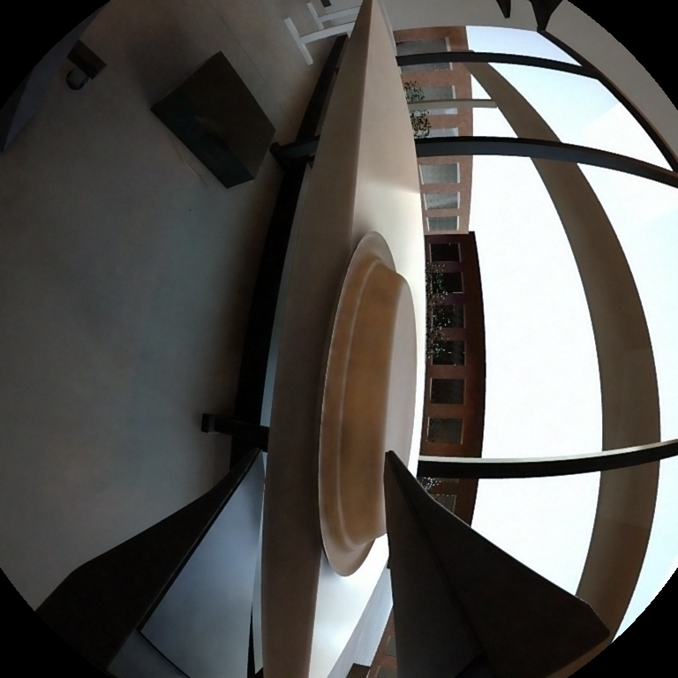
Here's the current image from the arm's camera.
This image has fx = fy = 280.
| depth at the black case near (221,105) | 0.70 m |
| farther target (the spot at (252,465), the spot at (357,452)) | the spot at (357,452) |
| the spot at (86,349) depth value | 0.52 m |
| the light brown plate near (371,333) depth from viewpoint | 0.11 m |
